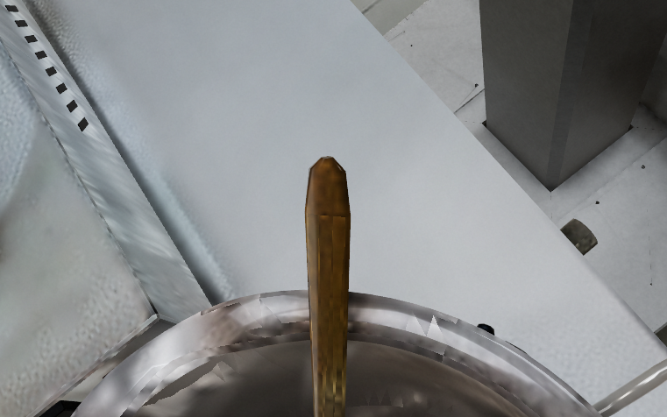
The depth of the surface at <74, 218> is 199 mm.
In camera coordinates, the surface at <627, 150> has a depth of 767 mm.
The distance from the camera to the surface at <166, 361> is 125 mm.
